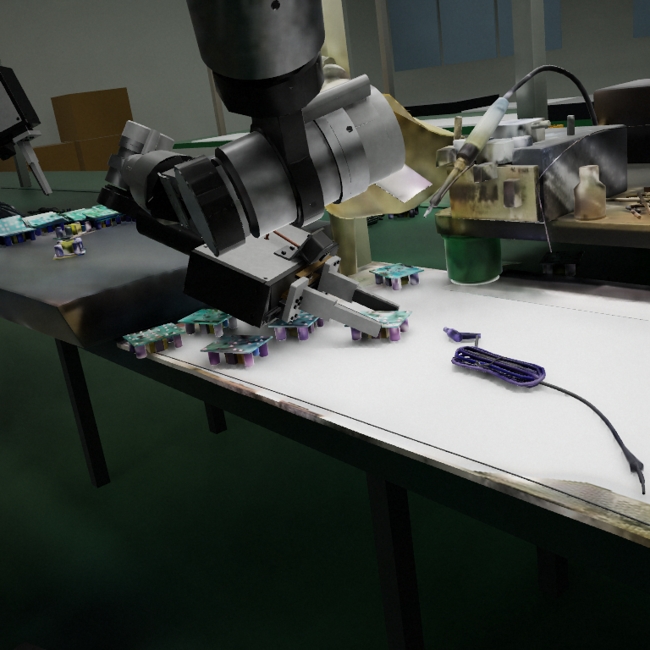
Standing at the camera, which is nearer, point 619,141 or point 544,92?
point 619,141

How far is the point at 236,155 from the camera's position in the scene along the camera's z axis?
43.5cm

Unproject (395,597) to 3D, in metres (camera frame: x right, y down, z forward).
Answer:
(0.107, 0.412, 1.138)

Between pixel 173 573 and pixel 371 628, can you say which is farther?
pixel 173 573

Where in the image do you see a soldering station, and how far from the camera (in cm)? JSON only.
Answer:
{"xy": [531, 168], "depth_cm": 69.2}

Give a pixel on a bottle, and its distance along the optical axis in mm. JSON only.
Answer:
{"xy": [591, 193], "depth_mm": 695}

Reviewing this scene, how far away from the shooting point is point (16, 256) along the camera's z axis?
105.8 cm

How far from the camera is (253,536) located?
1.783 m

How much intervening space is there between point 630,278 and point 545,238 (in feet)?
0.432

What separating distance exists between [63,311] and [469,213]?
1.388 ft

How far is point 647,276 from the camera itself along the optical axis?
2.624 ft

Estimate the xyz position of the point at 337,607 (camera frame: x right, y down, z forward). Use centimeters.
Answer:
(2.5, 56.5, 150.3)

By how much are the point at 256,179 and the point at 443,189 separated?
1.038 feet

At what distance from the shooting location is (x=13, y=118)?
1014 mm

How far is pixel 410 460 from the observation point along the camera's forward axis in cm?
50.1

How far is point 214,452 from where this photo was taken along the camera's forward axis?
2233 mm

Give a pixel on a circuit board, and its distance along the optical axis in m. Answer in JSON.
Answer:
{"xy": [140, 339], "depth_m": 0.737}

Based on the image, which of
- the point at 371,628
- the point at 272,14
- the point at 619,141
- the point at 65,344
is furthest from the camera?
the point at 65,344

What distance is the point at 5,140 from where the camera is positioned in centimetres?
103.3

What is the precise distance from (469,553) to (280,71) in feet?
4.671

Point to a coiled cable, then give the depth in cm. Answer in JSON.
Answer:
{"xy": [492, 362], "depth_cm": 57.6}
